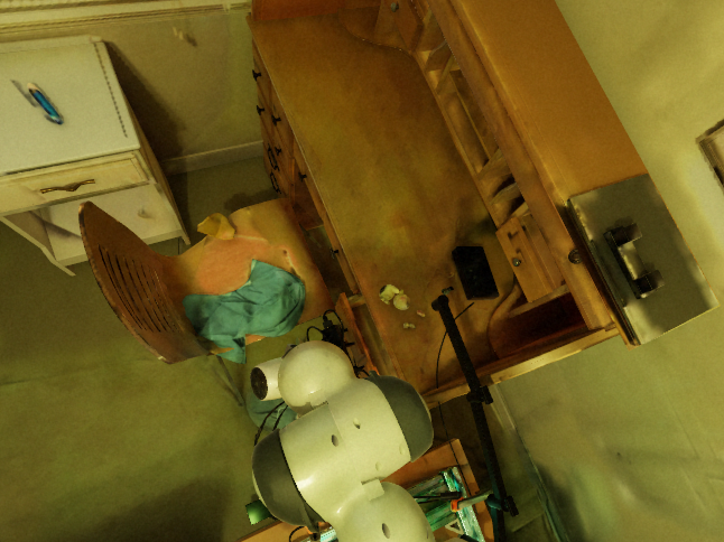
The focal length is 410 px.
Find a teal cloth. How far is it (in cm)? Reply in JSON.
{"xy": [275, 288], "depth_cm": 136.2}
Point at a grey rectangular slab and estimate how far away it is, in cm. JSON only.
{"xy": [615, 227], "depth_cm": 77.2}
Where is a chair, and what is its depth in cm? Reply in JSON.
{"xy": [128, 288], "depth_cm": 101.3}
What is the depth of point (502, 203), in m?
1.083
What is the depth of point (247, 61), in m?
1.446
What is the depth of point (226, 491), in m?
1.584
